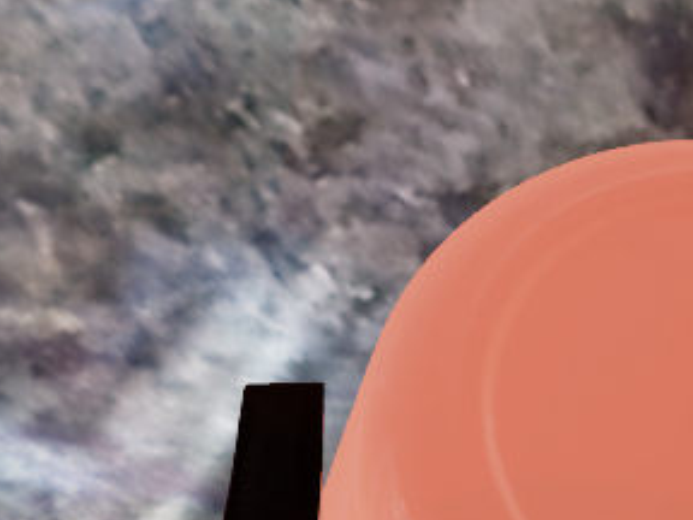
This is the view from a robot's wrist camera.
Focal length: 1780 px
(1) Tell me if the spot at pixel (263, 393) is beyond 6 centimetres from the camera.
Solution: Yes.
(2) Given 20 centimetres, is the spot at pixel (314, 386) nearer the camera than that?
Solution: Yes.
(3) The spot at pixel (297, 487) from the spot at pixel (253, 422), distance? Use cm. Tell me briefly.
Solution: 1.2 centimetres or so.
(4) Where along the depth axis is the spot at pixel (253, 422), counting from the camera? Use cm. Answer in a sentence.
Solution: That's 14.9 centimetres.
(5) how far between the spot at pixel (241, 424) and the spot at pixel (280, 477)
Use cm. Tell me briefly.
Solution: 1.0 centimetres or so.
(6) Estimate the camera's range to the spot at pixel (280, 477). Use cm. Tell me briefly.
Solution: Maybe 14.0 centimetres.
